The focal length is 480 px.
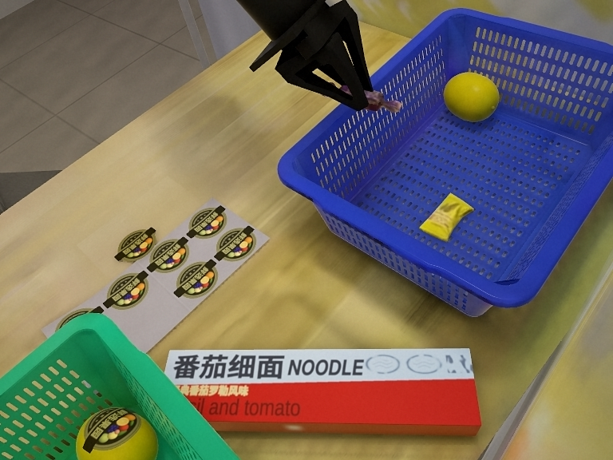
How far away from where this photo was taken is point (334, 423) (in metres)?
0.396

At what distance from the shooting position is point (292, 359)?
433 mm

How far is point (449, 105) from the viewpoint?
0.607 metres

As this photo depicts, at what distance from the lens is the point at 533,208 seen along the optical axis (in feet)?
1.729

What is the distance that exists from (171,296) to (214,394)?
14.5 cm

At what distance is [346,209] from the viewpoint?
0.430m

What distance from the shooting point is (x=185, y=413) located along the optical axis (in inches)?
13.45

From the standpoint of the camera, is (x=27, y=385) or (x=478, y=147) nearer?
(x=27, y=385)

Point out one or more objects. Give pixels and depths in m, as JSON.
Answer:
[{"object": "round label", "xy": [139, 250], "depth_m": 0.574}, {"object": "green plastic basket", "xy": [87, 334], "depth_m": 0.394}, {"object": "red noodle box", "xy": [397, 385], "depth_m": 0.406}, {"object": "label sheet", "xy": [146, 285], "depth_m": 0.543}, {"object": "purple wrapped candy", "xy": [379, 100], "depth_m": 0.458}, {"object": "yellow lemon", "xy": [464, 98], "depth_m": 0.585}]

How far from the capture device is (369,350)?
42.8cm

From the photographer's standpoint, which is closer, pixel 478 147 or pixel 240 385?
pixel 240 385

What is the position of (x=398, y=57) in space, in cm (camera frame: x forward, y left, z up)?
(55.6, -10.7, 19.9)

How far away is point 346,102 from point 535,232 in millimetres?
244

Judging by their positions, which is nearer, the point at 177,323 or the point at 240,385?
the point at 240,385

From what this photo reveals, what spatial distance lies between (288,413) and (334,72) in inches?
12.50

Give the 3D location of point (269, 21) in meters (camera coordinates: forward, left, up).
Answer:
(0.407, 0.031, 0.177)

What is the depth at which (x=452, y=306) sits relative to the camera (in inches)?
18.53

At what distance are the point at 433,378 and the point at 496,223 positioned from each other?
0.665ft
